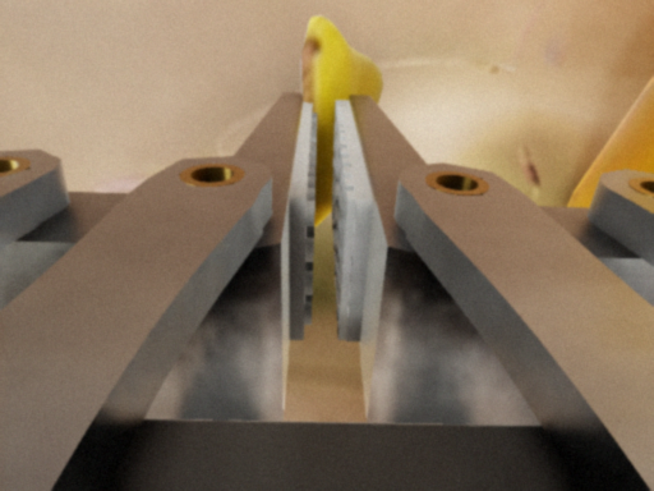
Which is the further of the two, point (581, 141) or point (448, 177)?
point (581, 141)

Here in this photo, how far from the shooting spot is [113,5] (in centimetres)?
9.6

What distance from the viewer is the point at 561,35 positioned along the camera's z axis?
18.0 cm

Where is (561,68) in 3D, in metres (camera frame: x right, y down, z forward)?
(0.098, -0.074, 0.193)

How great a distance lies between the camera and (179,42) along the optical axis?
0.114 m

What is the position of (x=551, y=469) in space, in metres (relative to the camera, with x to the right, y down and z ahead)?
(0.011, 0.011, 0.023)

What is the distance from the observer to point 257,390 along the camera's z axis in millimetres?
50

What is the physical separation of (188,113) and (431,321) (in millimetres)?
112

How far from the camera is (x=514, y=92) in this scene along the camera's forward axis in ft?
0.640

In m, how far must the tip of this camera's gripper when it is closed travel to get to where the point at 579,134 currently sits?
0.141

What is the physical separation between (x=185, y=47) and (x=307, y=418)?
10.7 centimetres

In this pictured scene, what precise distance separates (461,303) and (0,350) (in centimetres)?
2.8

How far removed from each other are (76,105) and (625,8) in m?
0.187

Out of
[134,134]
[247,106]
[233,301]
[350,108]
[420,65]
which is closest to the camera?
[233,301]

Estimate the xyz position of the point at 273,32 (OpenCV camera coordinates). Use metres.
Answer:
(-0.015, -0.060, 0.131)

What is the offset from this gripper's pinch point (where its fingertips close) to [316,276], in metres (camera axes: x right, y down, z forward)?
(-0.003, 0.032, 0.055)

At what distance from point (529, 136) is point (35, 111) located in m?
0.175

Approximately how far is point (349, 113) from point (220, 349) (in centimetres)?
5.8

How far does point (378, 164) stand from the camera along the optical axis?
6.1 cm

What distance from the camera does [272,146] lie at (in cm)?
6.6

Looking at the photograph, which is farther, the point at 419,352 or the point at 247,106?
the point at 247,106

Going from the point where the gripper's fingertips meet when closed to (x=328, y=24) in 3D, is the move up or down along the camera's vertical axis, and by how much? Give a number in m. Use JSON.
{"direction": "up", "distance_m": 0.024}

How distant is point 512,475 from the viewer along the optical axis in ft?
0.074

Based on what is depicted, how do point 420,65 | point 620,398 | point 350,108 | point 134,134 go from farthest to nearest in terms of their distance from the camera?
1. point 420,65
2. point 134,134
3. point 350,108
4. point 620,398

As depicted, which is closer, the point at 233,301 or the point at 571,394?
the point at 571,394

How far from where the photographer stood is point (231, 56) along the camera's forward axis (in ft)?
0.421

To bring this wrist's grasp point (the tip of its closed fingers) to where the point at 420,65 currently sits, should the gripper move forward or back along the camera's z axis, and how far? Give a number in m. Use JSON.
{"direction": "forward", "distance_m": 0.075}
